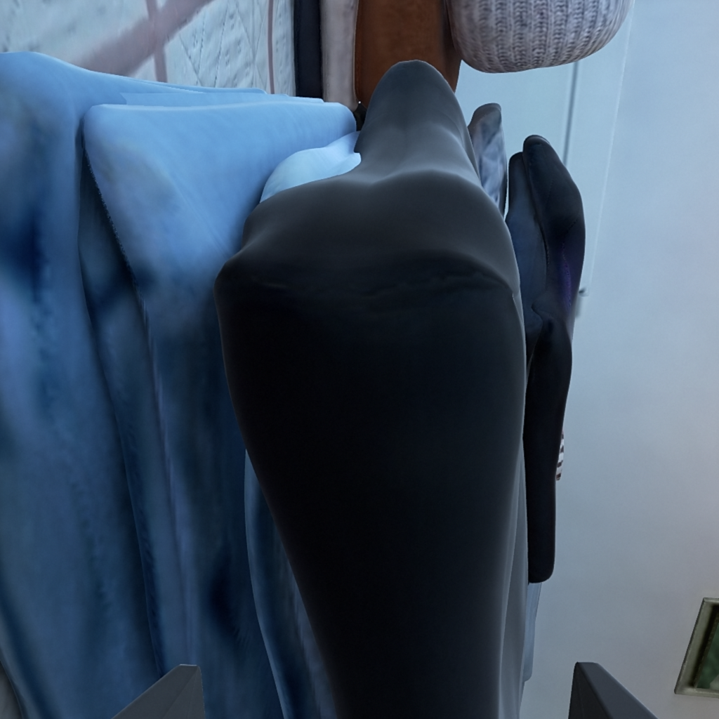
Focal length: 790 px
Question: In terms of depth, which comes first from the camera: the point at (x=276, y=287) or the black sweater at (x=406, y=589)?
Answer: Comparing how far the point at (x=276, y=287) and the black sweater at (x=406, y=589) are from the camera, the nearer is the point at (x=276, y=287).

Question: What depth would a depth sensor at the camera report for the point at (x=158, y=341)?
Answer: The distance from the camera to the point at (x=158, y=341) is 14.7 centimetres.

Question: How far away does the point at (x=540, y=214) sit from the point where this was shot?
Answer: The point at (x=540, y=214) appears at a camera distance of 53.5 centimetres.

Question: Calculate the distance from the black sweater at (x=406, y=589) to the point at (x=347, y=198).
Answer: The straight-line distance between the black sweater at (x=406, y=589) and the point at (x=347, y=198) is 6.3 centimetres.

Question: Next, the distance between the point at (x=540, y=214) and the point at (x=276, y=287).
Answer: The distance of the point at (x=540, y=214) from the point at (x=276, y=287) is about 46.5 centimetres.

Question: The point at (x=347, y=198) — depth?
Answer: From the lens, the point at (x=347, y=198) is about 12.9 centimetres away.

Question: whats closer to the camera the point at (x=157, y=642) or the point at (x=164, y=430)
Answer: The point at (x=157, y=642) and the point at (x=164, y=430) differ in depth, and the closer of them is the point at (x=164, y=430).

